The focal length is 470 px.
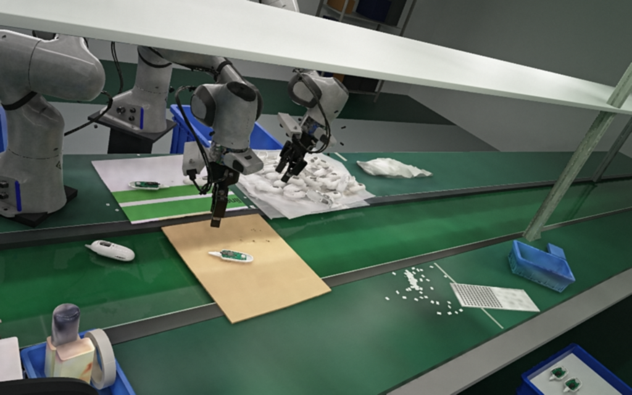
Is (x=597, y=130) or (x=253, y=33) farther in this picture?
(x=597, y=130)

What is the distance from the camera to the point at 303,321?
3.611ft

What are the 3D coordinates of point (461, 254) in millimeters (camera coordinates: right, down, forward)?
(502, 196, 1633)

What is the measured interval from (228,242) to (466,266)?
2.630 ft

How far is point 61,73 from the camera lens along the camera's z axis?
0.96 m

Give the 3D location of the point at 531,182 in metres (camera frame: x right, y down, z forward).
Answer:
(1.177, -0.079, 2.597)

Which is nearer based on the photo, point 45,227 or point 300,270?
point 45,227

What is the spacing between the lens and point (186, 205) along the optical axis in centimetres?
134.1

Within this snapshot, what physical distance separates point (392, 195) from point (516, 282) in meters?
0.55

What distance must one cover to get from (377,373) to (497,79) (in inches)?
32.91

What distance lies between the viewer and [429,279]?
4.687 ft

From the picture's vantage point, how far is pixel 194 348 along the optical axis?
36.92 inches

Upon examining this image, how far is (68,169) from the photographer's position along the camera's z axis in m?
1.32

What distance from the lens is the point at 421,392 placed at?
1055 millimetres

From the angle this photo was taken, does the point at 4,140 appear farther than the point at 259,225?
Yes

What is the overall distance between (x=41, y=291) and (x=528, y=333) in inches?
49.98

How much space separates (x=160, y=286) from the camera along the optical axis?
1.07m

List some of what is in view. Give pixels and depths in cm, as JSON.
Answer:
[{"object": "blue plastic bin", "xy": [552, 274], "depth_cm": 158.4}, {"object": "white bag", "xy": [392, 170], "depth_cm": 203.5}, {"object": "flat tan board", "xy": [282, 271], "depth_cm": 122.6}, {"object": "electronic assembly", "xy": [232, 255], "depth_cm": 119.0}]
